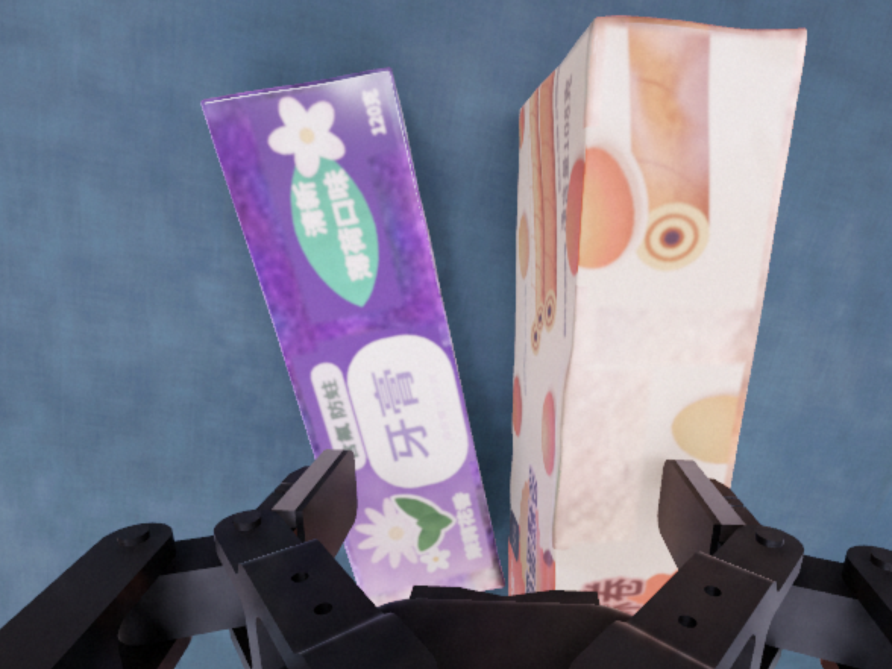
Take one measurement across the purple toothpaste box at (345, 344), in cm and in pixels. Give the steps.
Physical size: about 5.6 cm
Opposite edges: (283, 358), (447, 322)
Size in the image = sqrt((447 - 283)^2 + (358 - 322)^2) = 168 px
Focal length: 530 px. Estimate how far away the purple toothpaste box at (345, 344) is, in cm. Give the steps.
Distance from the camera = focal length * physical size / size in the image = 530 * 5.6 / 168 = 17.7 cm
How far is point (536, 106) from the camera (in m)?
0.171
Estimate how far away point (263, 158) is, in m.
0.159
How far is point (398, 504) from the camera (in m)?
0.199
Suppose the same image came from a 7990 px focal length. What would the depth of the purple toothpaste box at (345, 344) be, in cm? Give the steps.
Distance from the camera = focal length * physical size / size in the image = 7990 * 5.6 / 168 = 266.3 cm
